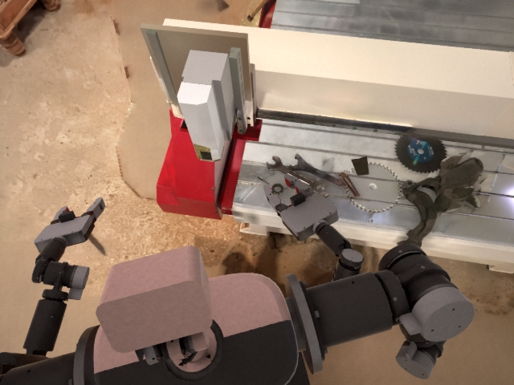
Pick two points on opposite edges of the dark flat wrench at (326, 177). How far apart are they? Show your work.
Actual span ≈ 19.3 cm
Edge pixels: (297, 163), (345, 187)
Span in the image = √((345 − 297)² + (187 − 163)²) = 54 px
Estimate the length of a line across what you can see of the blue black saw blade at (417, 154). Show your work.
Actual span ≈ 17.5 cm
Edge pixels: (395, 152), (444, 158)
Span in the image = √((444 − 395)² + (158 − 152)²) = 49 px
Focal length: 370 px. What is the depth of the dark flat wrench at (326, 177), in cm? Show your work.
Depth = focal length × actual span / span in the image = 370 × 19.3 / 54 = 132.2 cm
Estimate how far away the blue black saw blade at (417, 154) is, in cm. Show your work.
Depth = focal length × actual span / span in the image = 370 × 17.5 / 49 = 132.1 cm
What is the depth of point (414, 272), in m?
0.635
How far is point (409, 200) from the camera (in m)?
1.288
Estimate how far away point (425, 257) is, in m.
0.669
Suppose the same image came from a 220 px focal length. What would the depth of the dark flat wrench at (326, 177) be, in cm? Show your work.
Depth = focal length × actual span / span in the image = 220 × 19.3 / 54 = 78.6 cm
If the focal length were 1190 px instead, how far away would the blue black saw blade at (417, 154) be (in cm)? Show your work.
Depth = focal length × actual span / span in the image = 1190 × 17.5 / 49 = 425.0 cm
